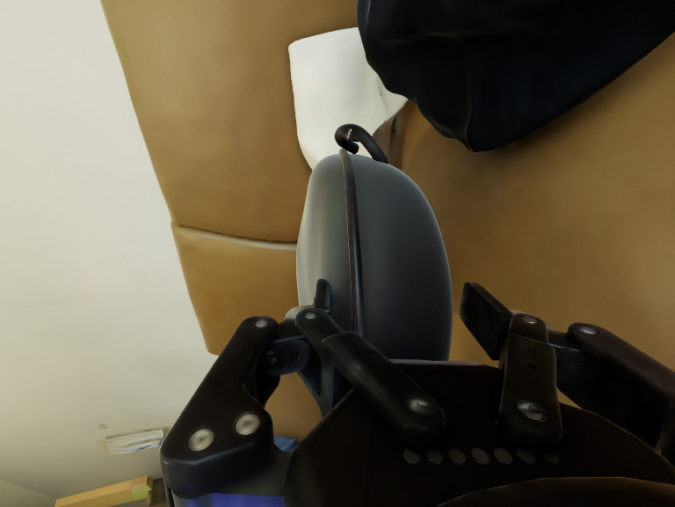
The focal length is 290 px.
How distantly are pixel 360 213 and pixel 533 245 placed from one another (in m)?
0.17

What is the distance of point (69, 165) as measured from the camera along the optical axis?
630 mm

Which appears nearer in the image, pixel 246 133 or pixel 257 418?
pixel 257 418

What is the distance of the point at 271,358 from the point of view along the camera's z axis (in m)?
0.11

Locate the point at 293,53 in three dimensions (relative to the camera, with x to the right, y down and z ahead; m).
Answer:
(-0.059, -0.267, 0.389)

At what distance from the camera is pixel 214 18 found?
378mm

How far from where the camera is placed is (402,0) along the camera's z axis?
18.0cm

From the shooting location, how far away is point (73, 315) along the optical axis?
91.9 centimetres

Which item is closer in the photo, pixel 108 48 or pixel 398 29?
pixel 398 29

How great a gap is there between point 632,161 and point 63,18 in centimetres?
76.9

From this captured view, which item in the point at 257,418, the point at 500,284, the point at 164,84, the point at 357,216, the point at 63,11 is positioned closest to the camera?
the point at 257,418

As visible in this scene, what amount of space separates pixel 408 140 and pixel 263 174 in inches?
10.32

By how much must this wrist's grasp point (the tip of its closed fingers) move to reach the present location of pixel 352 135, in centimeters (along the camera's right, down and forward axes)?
(-2.2, -9.2, 0.9)

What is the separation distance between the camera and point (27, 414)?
3.995ft

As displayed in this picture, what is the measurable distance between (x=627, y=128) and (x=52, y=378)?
5.413 feet

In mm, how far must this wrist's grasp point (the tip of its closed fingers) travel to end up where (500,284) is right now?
143

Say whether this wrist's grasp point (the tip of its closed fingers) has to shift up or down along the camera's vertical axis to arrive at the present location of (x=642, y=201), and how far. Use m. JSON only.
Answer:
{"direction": "up", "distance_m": 0.050}

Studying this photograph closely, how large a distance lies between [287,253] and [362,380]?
2.050 feet

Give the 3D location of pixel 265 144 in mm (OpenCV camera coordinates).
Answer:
(-120, -181, 488)

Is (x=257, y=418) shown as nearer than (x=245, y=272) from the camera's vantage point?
Yes

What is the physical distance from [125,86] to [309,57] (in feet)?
1.37

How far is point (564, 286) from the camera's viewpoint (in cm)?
20.8

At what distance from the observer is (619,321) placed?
0.18m

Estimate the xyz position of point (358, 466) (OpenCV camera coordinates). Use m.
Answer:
(0.004, 0.044, 0.061)

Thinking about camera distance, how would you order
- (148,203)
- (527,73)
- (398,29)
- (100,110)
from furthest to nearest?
1. (148,203)
2. (100,110)
3. (398,29)
4. (527,73)

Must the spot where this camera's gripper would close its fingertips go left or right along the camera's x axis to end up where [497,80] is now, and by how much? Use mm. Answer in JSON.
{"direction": "right", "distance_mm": 74}

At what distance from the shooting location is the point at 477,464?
6.1 centimetres
